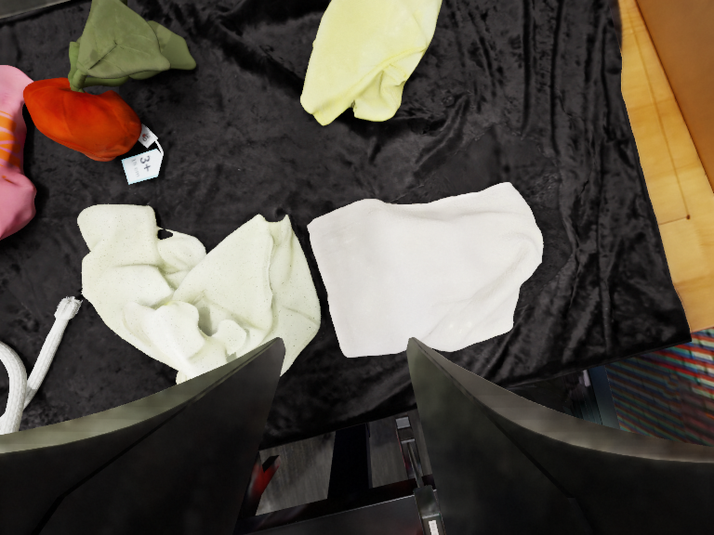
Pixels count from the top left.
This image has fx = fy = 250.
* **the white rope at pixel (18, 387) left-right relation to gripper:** Left
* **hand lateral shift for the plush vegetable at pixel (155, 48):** 184 mm to the left
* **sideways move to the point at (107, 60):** 226 mm to the left
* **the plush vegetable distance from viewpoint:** 237 mm
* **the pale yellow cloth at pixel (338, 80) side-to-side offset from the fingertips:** 15 mm to the left
